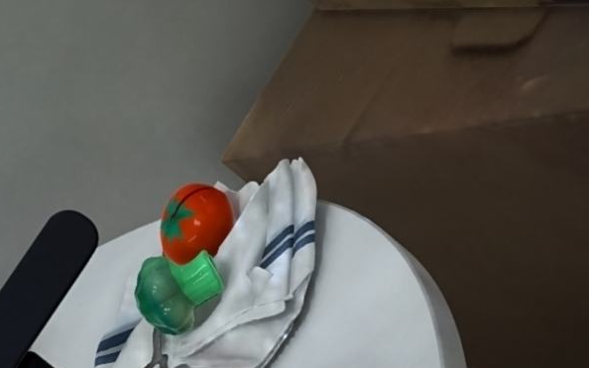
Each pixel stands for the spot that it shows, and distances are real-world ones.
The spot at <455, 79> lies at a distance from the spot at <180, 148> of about 1 ft.
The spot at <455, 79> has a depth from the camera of 13 ft.
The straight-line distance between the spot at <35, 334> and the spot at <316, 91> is 5 ft.
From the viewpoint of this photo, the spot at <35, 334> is 9 ft away.
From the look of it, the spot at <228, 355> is 11 ft from the camera.
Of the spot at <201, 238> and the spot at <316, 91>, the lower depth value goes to the spot at <201, 238>.
